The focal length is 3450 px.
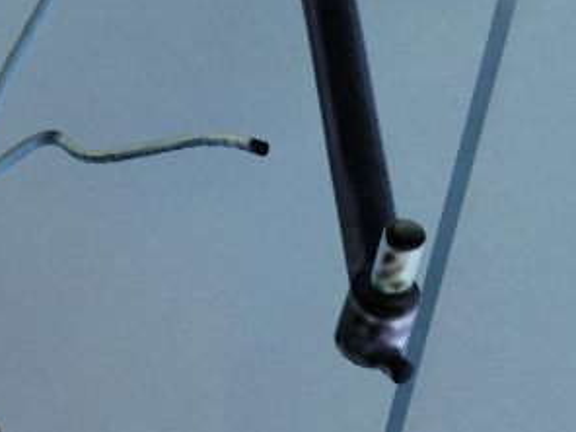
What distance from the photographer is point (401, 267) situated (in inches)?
54.59

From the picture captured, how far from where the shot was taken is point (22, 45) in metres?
1.473

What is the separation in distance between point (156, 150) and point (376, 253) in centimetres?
11.4

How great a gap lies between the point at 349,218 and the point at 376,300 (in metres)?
0.054

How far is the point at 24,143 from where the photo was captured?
140.8 centimetres

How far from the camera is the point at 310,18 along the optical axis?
5.061 ft

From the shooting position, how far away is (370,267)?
4.625 feet

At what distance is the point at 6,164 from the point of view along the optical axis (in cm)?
140.0

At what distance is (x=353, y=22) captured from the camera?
153.3cm

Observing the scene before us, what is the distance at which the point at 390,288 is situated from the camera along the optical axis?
1394 millimetres

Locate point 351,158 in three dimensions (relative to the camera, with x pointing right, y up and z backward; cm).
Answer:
(2.7, 2.4, -146.2)

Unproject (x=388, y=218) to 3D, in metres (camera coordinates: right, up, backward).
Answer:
(0.042, -0.001, -1.435)

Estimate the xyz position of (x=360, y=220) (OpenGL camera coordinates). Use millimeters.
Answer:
(30, -2, -1433)

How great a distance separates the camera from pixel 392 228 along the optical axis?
54.52 inches

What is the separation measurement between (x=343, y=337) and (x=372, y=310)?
0.025m
